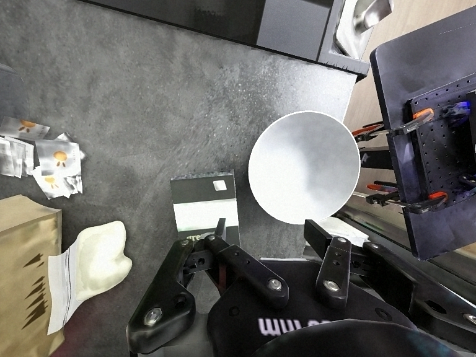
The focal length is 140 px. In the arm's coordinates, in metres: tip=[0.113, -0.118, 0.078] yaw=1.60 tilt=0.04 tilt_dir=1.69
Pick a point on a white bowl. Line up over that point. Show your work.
White bowl: pixel (308, 163)
Spot straight below the gripper: (250, 194)
Offset right in the picture ≈ 0.111 m
Offset up in the picture ≈ 0.064 m
Picture right, in the arm's axes = (cos(yaw), sin(yaw)) = (cos(1.60), sin(1.60)) = (-0.029, 1.000)
Picture up, in the arm's axes = (-sin(yaw), cos(yaw)) = (-1.000, -0.029)
Move = offset right × picture right + offset up × picture up = 0.111 × (-0.029, 1.000) + 0.064 × (-1.000, -0.029) = (-0.067, 0.109) m
New position = tip + move = (0.113, -0.118) + (-0.067, 0.109) = (0.046, -0.009) m
Length of the move = √((-0.067)² + 0.109²) = 0.128 m
Lined up to begin with (within 0.02 m)? 0.128 ≥ 0.02, so no
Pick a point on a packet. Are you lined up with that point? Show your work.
Packet: pixel (30, 154)
Spot straight below the gripper: (250, 194)
Offset right in the picture ≈ -0.399 m
Offset up in the picture ≈ 0.075 m
Picture right, in the arm's axes = (cos(yaw), sin(yaw)) = (cos(1.60), sin(1.60)) = (-0.029, 1.000)
Picture up, in the arm's axes = (-sin(yaw), cos(yaw)) = (-1.000, -0.029)
Move = offset right × picture right + offset up × picture up = -0.399 × (-0.029, 1.000) + 0.075 × (-1.000, -0.029) = (-0.063, -0.401) m
New position = tip + move = (0.113, -0.118) + (-0.063, -0.401) = (0.050, -0.519) m
Length of the move = √((-0.063)² + (-0.401)²) = 0.406 m
Lined up (within 0.02 m)? 0.406 ≥ 0.02, so no
